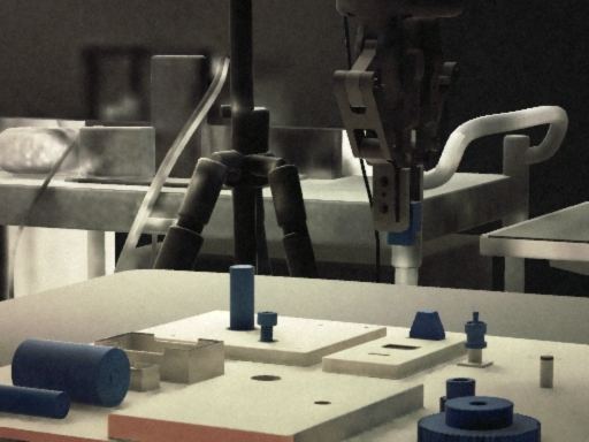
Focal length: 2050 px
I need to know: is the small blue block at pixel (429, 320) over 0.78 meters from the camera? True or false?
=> true
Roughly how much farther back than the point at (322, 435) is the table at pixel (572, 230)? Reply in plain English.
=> Approximately 1.71 meters.
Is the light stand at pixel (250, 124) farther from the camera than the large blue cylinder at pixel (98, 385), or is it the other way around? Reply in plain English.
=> The light stand, I'd say.
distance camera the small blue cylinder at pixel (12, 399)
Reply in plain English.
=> 1.09 meters or so.
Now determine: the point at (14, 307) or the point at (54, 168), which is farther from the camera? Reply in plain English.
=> The point at (54, 168) sits farther back.
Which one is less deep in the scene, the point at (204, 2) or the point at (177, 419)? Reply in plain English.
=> The point at (177, 419) is the nearer one.
